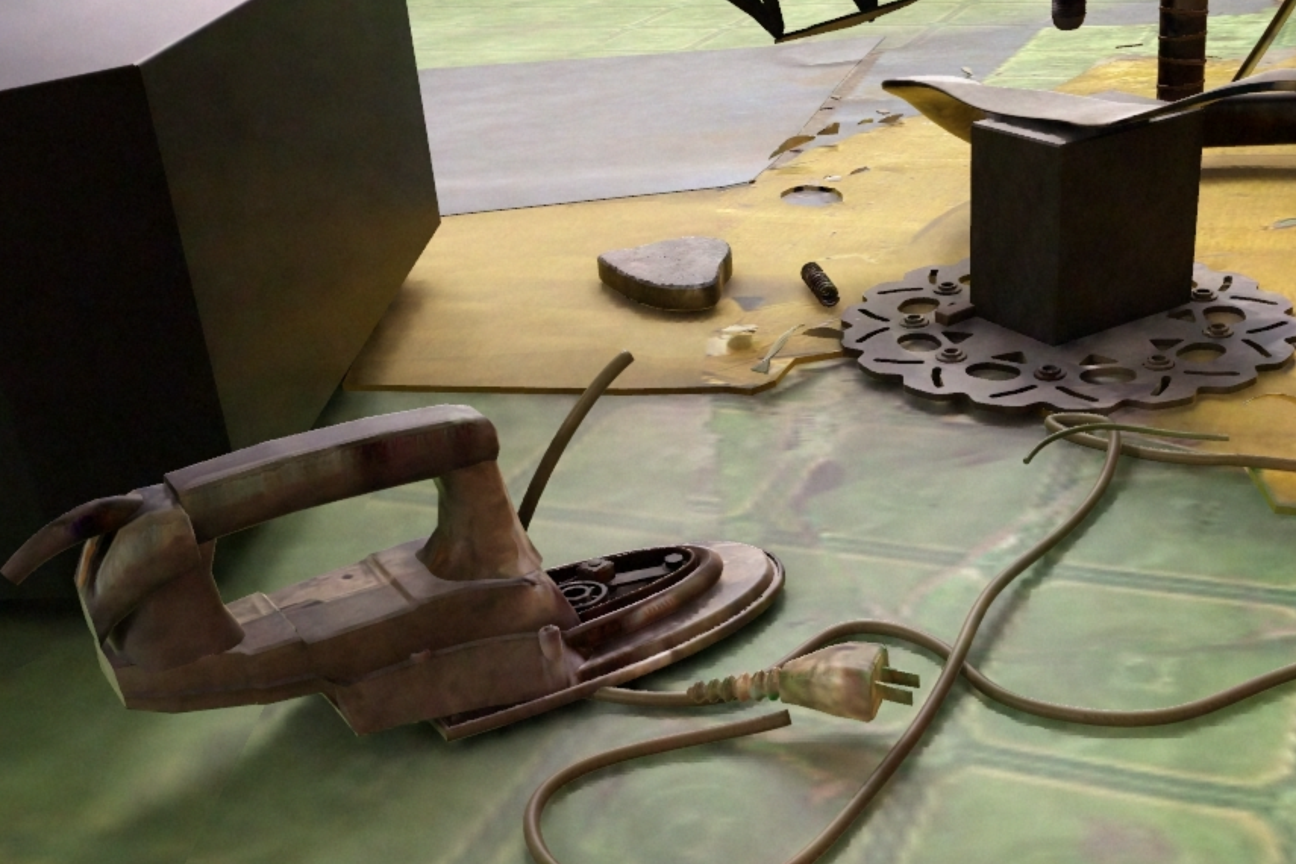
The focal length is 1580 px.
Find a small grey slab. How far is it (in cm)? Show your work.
Position in the image: (698, 267)
Edges: (598, 273), (731, 273)
Size in the image = 731 - 598 = 133 px
Real size ≈ 9.5 cm
Depth = focal length * real size / size in the image = 1580 * 9.5 / 133 = 112.9 cm
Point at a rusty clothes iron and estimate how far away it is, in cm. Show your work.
Position in the image: (402, 649)
Edges: (356, 420), (428, 719)
Size in the image = sqrt((428 - 356)^2 + (719 - 420)^2) = 308 px
Real size ≈ 12.2 cm
Depth = focal length * real size / size in the image = 1580 * 12.2 / 308 = 62.6 cm
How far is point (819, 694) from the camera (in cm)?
61.5
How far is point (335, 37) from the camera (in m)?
0.911
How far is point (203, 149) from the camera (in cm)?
70.2
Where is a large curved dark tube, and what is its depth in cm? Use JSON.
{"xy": [1267, 118], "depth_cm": 124.7}
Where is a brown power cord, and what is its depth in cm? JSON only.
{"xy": [813, 678], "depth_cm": 61.5}
